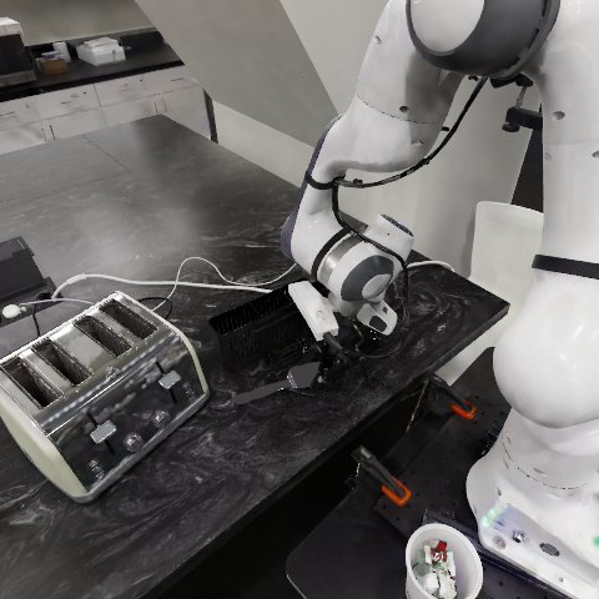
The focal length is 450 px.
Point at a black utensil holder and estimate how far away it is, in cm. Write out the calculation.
Pixel: (262, 338)
Opposite edges: (253, 299), (279, 359)
Span in the image = sqrt((279 - 253)**2 + (359 - 299)**2) = 65 px
True span ~ 13.7 cm
Distance from the camera = focal length * true span / span in the image = 450 * 13.7 / 65 = 94.8 cm
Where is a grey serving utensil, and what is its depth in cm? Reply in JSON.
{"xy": [301, 379], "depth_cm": 88.2}
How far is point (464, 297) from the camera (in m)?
1.095
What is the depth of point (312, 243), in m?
0.685
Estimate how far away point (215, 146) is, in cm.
180.6
